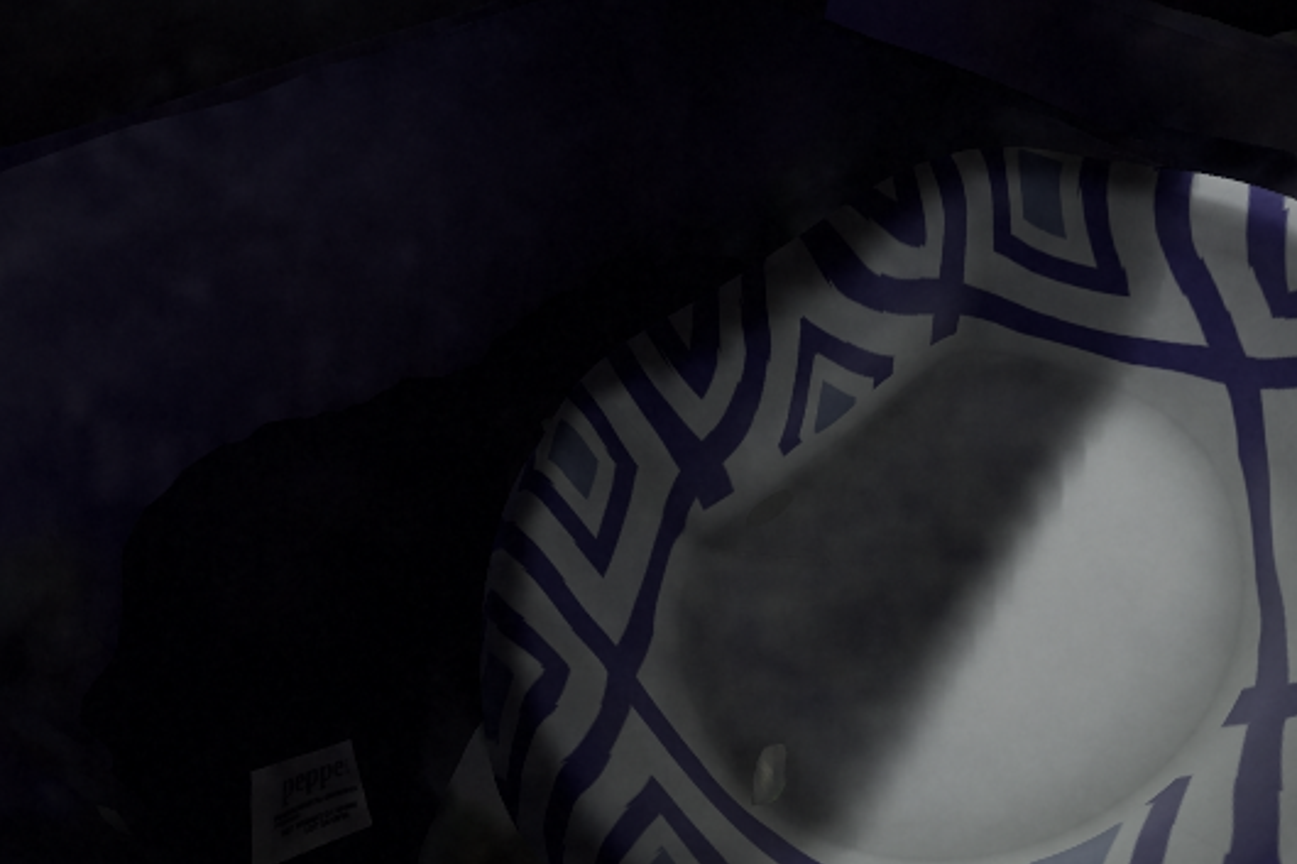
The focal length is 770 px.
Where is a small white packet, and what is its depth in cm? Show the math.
Position in the image: (299, 813)
Opposite edges: (286, 760), (315, 847)
Span in pixels = √((315 − 286)² + (847 − 760)²) = 92 px
Actual span ≈ 2.6 cm
Depth = focal length × actual span / span in pixels = 770 × 2.6 / 92 = 21.8 cm
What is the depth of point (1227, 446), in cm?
12.9
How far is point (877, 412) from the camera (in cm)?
16.8
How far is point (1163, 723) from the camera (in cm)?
11.2
